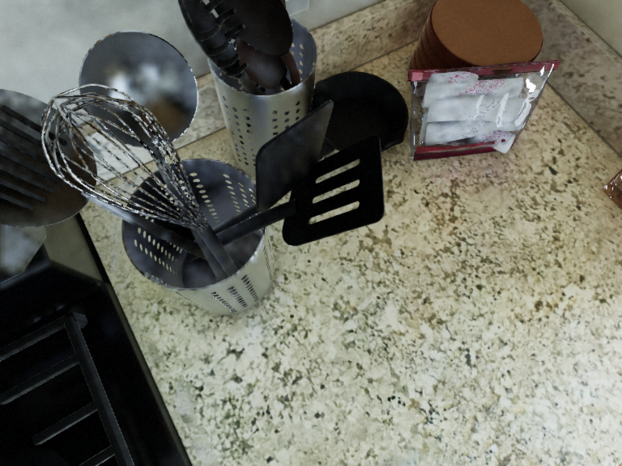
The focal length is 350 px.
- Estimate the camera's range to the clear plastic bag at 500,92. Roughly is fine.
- Approx. 0.47 m.
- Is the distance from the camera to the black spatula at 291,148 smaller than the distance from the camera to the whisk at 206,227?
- Yes.
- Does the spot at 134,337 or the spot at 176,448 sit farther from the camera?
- The spot at 134,337.
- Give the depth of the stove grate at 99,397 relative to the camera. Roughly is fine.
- Approx. 0.37 m.
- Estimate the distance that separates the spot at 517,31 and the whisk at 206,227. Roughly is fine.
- Approx. 0.51 m.
